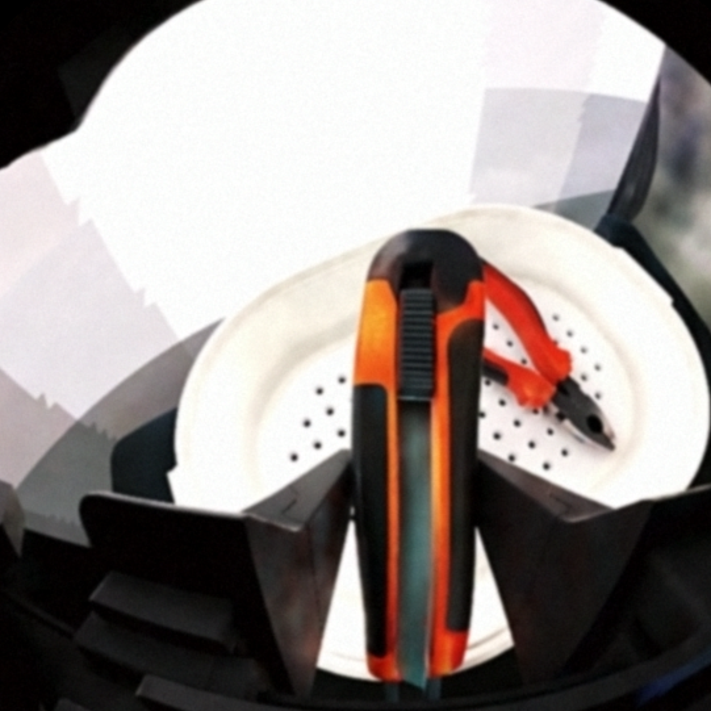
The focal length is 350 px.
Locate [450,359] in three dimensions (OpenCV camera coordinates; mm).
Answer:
(25, 1, 92)

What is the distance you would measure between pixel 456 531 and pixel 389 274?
0.240 ft

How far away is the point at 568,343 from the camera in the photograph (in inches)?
8.52

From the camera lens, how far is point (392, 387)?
90 mm

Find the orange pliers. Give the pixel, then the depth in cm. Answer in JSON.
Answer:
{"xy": [598, 429], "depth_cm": 17.2}

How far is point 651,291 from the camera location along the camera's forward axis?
17.8 centimetres

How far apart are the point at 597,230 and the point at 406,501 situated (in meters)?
0.38

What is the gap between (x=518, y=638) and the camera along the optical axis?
56 millimetres

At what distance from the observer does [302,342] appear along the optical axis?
23.0 cm

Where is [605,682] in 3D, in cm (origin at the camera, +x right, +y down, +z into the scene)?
(2.6, 3.3, 1.8)

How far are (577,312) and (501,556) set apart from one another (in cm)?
22.2

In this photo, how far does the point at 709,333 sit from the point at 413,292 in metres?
0.33

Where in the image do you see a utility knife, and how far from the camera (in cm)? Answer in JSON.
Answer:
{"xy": [406, 636], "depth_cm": 7.8}

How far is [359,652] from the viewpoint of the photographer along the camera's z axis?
4.24 inches

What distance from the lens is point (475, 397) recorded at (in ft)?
0.30

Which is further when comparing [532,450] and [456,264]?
[532,450]

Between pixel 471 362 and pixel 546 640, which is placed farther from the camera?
pixel 471 362

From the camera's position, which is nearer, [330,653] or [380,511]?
[380,511]

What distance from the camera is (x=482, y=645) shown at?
0.10 metres
